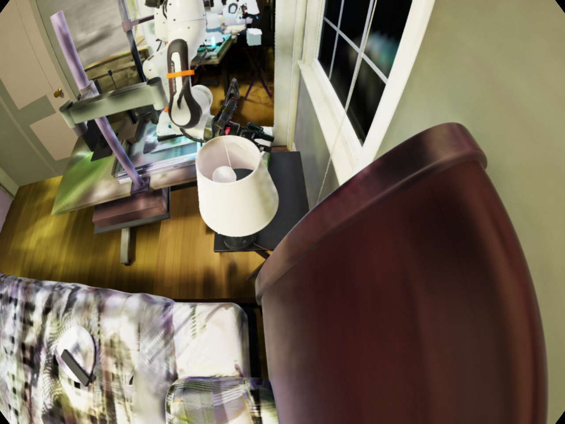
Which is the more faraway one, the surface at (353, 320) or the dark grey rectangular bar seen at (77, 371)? the dark grey rectangular bar seen at (77, 371)
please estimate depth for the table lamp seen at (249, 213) roughly 545 mm
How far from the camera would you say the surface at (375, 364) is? roughly 239 mm
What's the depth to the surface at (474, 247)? roughly 191 mm
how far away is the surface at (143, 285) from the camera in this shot roughly 1352 mm
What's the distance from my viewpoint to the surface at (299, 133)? roughly 1640 mm
